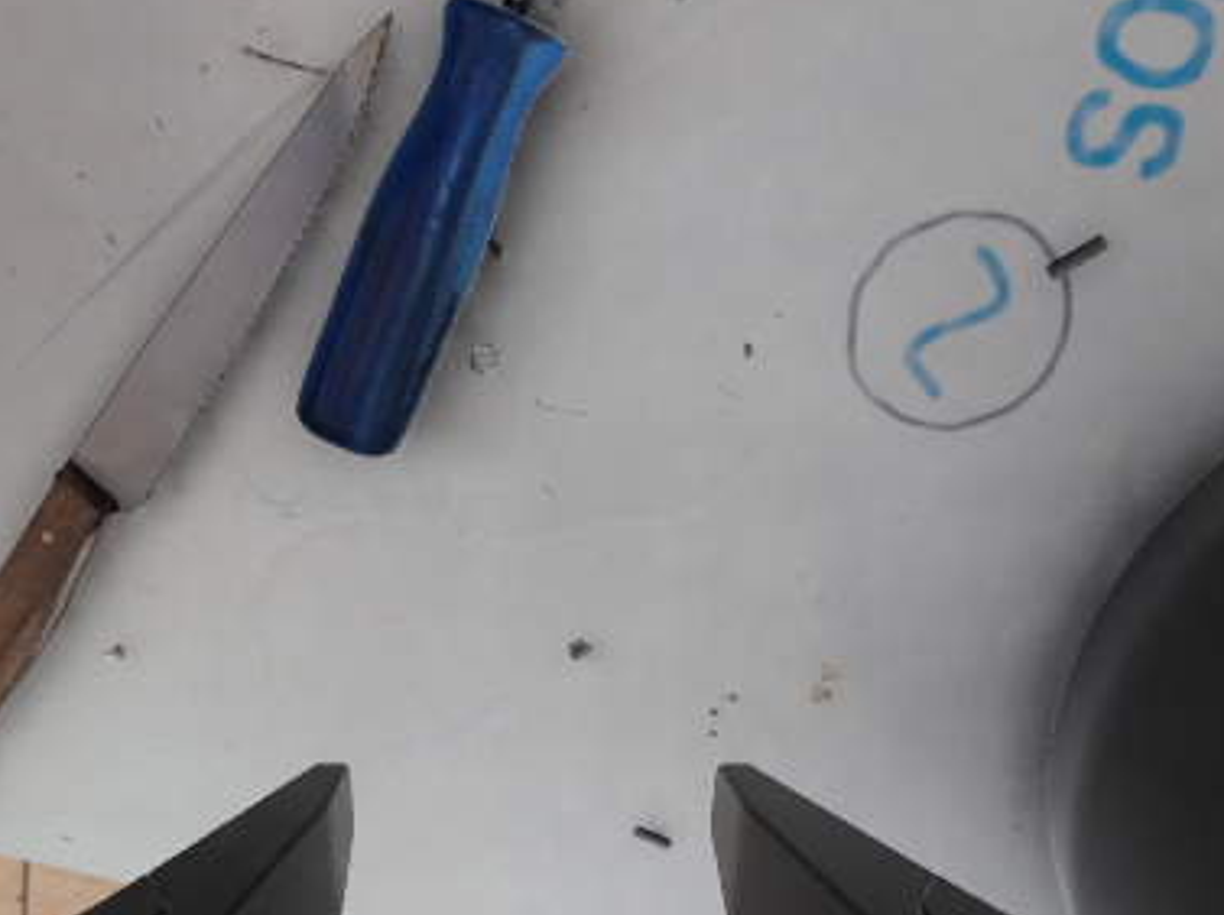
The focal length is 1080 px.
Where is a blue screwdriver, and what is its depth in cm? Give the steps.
Position in the image: (410, 248)
Opposite edges: (406, 128), (509, 167)
Apparent span = √((509 − 406)² + (167 − 128)²) = 110 px
Actual span ≈ 1.9 cm
Depth = focal length × actual span ÷ apparent span = 1080 × 1.9 ÷ 110 = 18.7 cm
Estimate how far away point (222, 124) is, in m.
0.211
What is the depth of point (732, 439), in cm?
22.5
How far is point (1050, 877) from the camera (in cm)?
25.6
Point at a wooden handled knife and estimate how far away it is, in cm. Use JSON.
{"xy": [225, 277], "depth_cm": 21.6}
